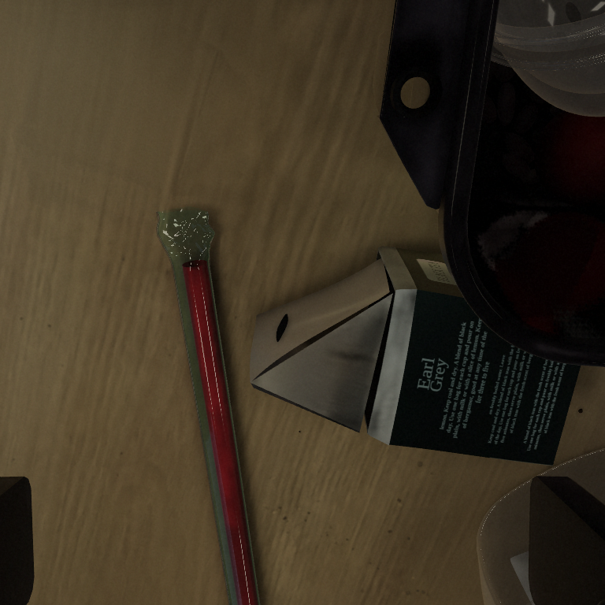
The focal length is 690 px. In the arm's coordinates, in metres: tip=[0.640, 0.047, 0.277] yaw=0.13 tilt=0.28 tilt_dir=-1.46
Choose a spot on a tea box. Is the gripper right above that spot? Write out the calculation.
Tea box: at (427, 396)
Going straight down, the gripper lands at: (295, 238)
Error right in the image: about 0.055 m
Error up in the image: about -0.052 m
Image right, in the arm's axes = (cos(yaw), sin(yaw)) = (cos(0.13), sin(0.13)) = (0.992, 0.130)
Image up, in the arm's axes = (-sin(yaw), cos(yaw)) = (-0.130, 0.992)
Move = error right * image right + error up * image up = 0.055 * (0.992, 0.130) + (-0.052) * (-0.130, 0.992) = (0.061, -0.044) m
Target = tip + move = (0.640, 0.047) + (0.061, -0.044) = (0.701, 0.003) m
Length of the move = sqrt(0.061^2 + (-0.044)^2) = 0.075 m
Lined up (within 0.02 m)? 0.075 >= 0.02, so no
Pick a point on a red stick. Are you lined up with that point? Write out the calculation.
Red stick: at (198, 308)
Going straight down, the gripper lands at: (295, 238)
Error right in the image: about -0.045 m
Error up in the image: about -0.030 m
Image right, in the arm's axes = (cos(yaw), sin(yaw)) = (cos(0.13), sin(0.13)) = (0.992, 0.130)
Image up, in the arm's axes = (-sin(yaw), cos(yaw)) = (-0.130, 0.992)
Move = error right * image right + error up * image up = -0.045 * (0.992, 0.130) + (-0.030) * (-0.130, 0.992) = (-0.041, -0.036) m
Target = tip + move = (0.640, 0.047) + (-0.041, -0.036) = (0.599, 0.011) m
Length of the move = sqrt((-0.041)^2 + (-0.036)^2) = 0.055 m
Lined up (within 0.02 m)? 0.055 >= 0.02, so no
